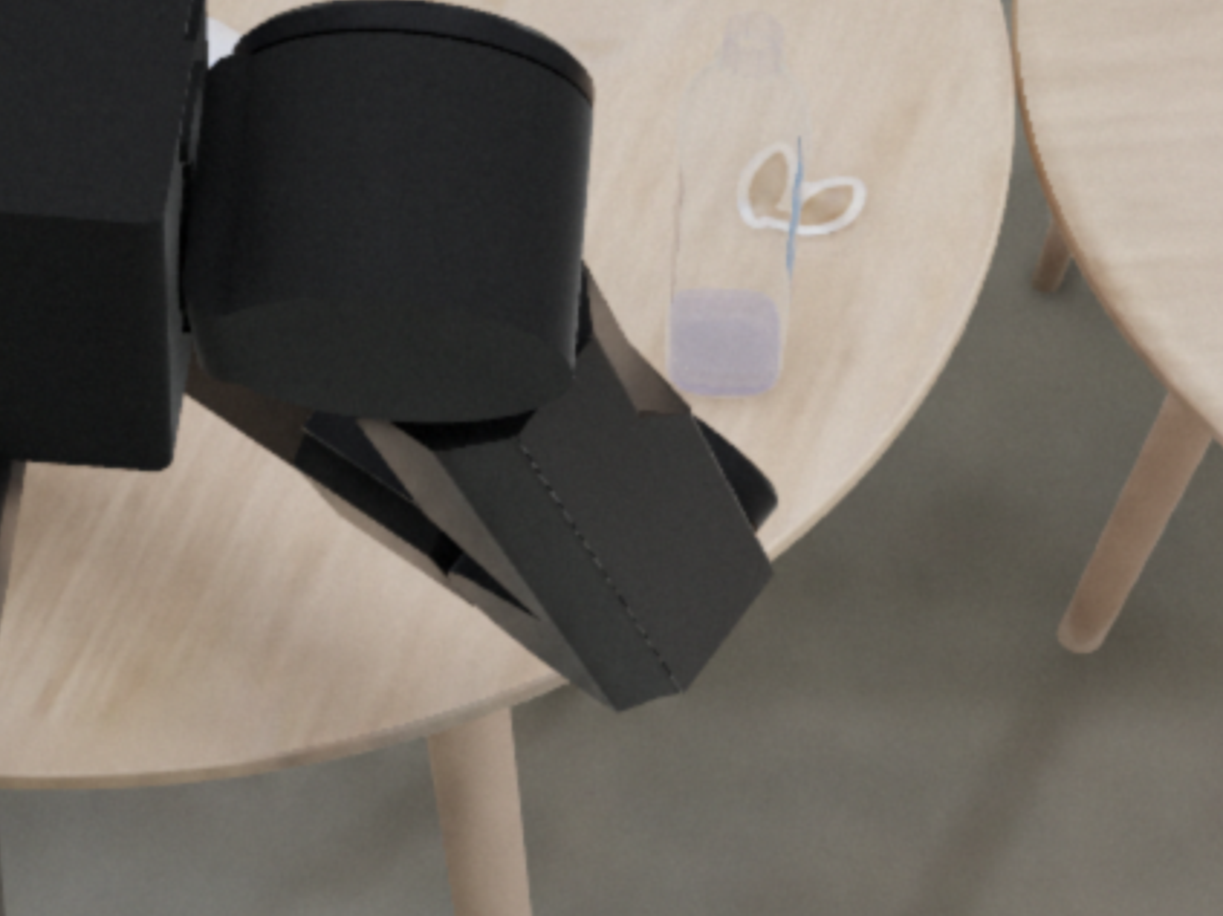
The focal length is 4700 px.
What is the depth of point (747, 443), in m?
2.19
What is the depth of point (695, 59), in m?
2.35
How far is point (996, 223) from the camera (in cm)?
229.4
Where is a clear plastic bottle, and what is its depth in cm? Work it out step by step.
Position in the image: (709, 273)
Opposite edges: (677, 200), (800, 207)
Apparent size = √((800 − 677)² + (207 − 200)²) = 123 px
Real size ≈ 5.6 cm
Depth = focal length × real size ÷ apparent size = 4700 × 5.6 ÷ 123 = 214.0 cm
